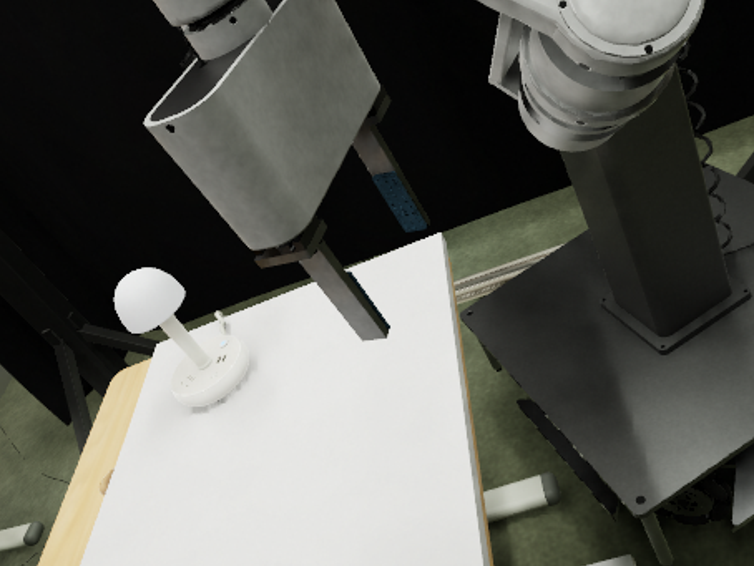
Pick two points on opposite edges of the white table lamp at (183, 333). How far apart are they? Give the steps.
True size ≈ 20.5 cm
Edge pixels: (137, 270), (227, 394)
Size in pixels = sqrt((227 - 137)^2 + (394 - 270)^2) = 153 px
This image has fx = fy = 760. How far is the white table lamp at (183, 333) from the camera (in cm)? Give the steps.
Distance = focal length * true size / size in pixels = 760 * 20.5 / 153 = 101.8 cm
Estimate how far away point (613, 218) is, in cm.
107.1
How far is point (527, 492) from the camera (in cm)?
139.6
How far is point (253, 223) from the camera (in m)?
0.397
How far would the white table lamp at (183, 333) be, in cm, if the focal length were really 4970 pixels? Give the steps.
Distance = focal length * true size / size in pixels = 4970 * 20.5 / 153 = 665.9 cm
